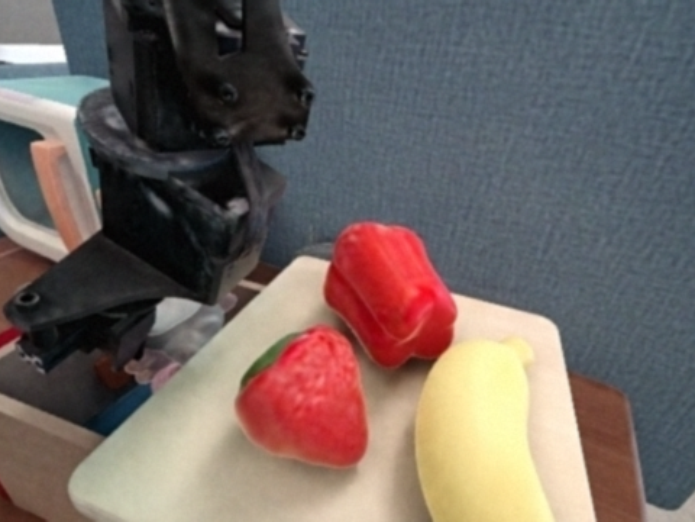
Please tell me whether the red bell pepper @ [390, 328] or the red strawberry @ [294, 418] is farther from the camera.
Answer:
The red bell pepper
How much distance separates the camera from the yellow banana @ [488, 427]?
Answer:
About 0.105 meters
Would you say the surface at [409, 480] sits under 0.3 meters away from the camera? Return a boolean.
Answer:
True
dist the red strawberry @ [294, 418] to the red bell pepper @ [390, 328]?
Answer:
About 0.052 meters
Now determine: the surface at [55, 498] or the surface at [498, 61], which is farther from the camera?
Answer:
The surface at [498, 61]
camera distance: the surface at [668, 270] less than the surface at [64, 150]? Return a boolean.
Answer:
True
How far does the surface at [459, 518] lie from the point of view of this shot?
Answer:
About 0.093 meters
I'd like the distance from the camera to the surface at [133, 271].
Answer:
About 0.135 meters
